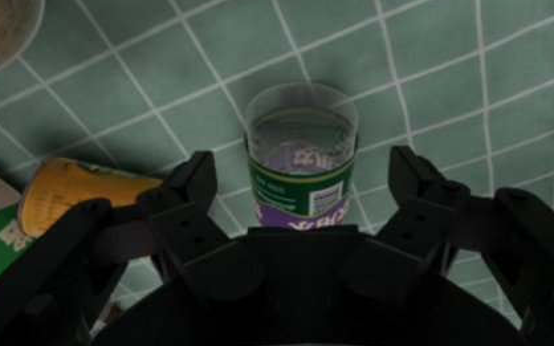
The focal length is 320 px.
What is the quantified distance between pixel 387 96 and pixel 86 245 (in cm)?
16.3

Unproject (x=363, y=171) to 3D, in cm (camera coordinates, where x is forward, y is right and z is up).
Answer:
(22.3, 6.1, 0.1)

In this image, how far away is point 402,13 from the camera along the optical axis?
15.8cm

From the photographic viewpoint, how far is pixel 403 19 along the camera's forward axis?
15.9 cm

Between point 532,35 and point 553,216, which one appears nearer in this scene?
point 553,216

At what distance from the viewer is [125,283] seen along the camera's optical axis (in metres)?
0.31

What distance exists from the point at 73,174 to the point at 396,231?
19.1 cm

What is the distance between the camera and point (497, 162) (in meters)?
0.21

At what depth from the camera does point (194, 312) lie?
6.8 centimetres

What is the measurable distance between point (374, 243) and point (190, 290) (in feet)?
0.14

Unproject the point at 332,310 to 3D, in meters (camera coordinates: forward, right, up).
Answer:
(0.064, 0.011, -0.027)

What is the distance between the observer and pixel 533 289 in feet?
0.26

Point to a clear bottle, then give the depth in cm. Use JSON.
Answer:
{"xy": [300, 157], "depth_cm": 14.2}

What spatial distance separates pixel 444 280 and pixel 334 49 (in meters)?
0.14

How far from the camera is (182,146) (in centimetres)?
21.5

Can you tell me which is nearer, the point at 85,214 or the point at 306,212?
the point at 85,214

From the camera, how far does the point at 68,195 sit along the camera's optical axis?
19.1cm

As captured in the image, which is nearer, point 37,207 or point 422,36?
point 422,36
